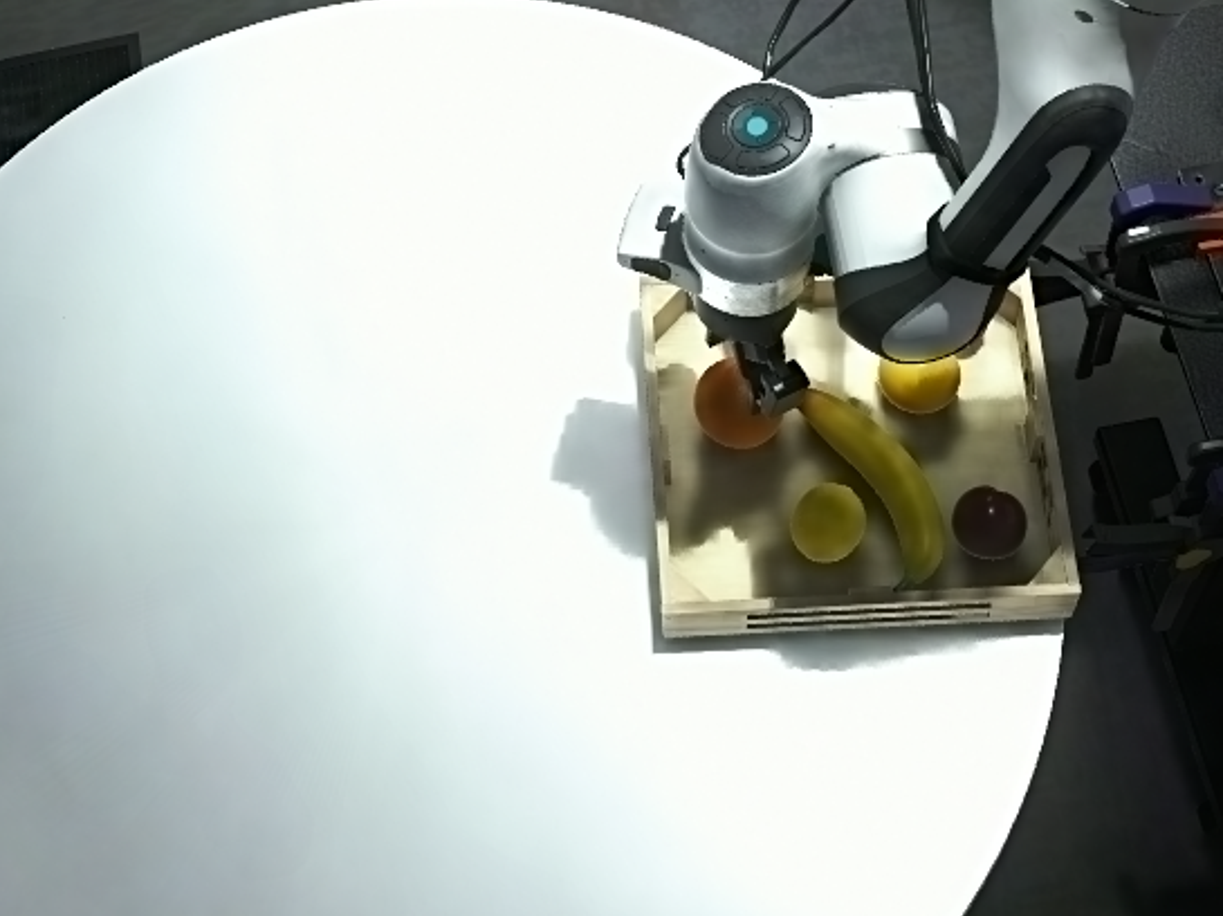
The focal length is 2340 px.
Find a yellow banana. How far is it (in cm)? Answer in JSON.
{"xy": [844, 434], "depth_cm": 179.1}
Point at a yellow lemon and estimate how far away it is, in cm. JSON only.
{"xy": [835, 526], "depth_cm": 173.8}
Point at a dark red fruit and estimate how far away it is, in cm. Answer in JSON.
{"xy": [990, 513], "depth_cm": 172.6}
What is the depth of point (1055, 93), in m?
1.33
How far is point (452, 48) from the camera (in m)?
2.06
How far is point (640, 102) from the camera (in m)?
2.00
